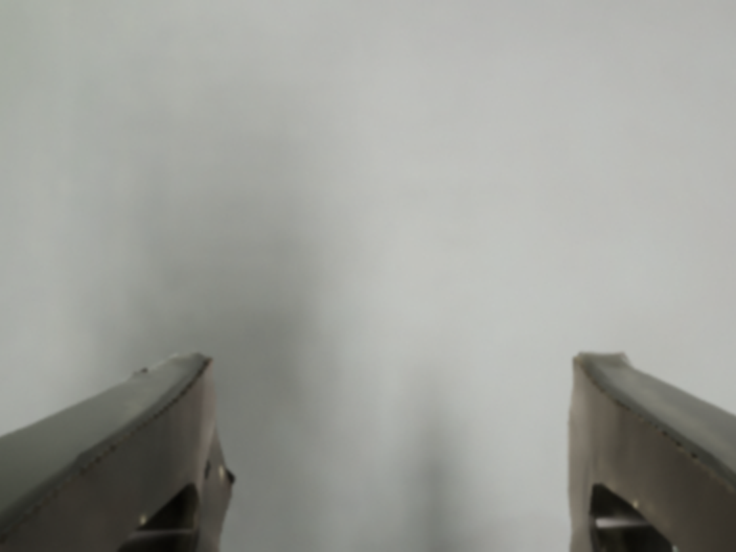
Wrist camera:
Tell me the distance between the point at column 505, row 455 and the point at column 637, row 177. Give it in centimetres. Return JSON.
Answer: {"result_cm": 6.1}
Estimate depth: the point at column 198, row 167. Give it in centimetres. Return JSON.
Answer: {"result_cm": 18.1}
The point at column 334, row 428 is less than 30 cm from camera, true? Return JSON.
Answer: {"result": true}
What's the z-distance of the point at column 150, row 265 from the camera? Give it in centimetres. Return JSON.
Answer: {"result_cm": 17.8}
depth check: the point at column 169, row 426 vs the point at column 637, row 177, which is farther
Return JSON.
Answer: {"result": "point at column 637, row 177"}
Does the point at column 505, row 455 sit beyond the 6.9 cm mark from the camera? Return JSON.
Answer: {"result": true}
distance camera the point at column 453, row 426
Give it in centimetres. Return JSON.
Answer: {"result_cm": 16.9}
